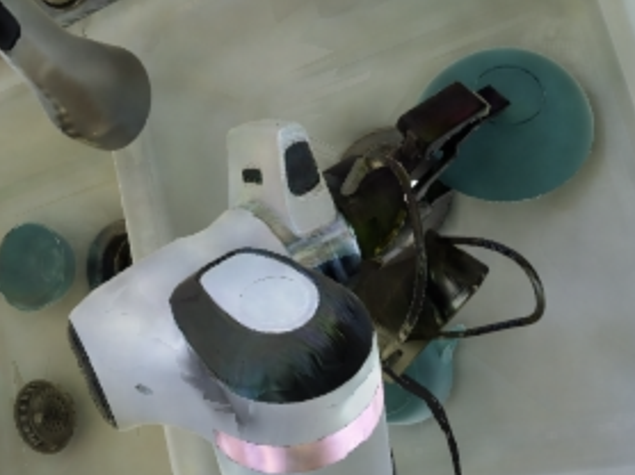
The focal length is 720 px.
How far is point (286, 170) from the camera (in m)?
0.427
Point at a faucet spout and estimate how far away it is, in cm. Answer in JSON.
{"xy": [101, 103], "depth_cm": 34.2}
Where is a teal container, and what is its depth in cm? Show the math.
Location: (35, 259)
Opposite edges: (14, 308), (54, 228)
Apparent size = sqrt((54 - 14)**2 + (308 - 228)**2) = 89 px
Actual size ~ 10.7 cm
Depth = focal length * actual size / apparent size = 720 * 10.7 / 89 = 86.6 cm
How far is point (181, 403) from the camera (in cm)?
35.5
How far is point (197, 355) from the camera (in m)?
0.348
